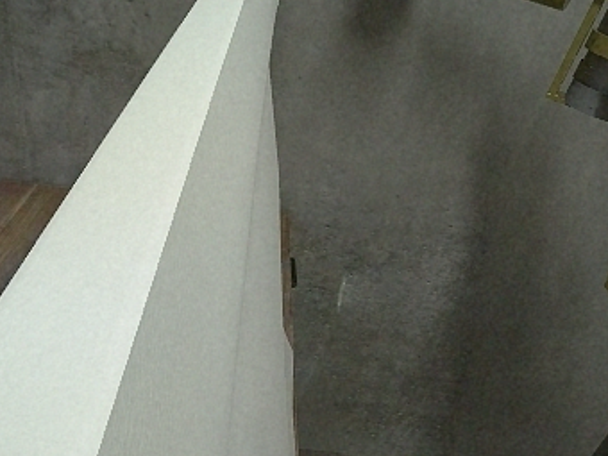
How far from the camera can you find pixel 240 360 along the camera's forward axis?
0.230m

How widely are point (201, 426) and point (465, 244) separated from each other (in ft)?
4.185

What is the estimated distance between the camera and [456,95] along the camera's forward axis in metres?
1.112

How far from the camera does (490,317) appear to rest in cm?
144.5

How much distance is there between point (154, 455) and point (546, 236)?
1369 mm

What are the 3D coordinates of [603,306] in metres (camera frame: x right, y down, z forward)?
(0.763, 0.202, 1.436)

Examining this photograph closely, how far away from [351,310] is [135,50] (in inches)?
31.60

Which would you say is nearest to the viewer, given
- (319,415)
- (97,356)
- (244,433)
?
(97,356)

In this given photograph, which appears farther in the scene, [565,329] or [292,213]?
[565,329]

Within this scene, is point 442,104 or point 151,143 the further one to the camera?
point 442,104

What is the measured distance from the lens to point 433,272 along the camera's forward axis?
4.454ft

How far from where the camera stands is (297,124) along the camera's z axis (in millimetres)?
1132

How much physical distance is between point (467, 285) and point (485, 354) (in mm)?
263

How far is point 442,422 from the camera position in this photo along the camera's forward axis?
1.679 m

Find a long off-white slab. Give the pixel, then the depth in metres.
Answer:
[176, 372], 0.085 metres

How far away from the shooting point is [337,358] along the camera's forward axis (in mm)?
1513

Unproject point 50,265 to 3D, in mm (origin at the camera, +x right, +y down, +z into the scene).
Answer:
(-36, 5, 77)

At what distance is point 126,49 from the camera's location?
3.396ft
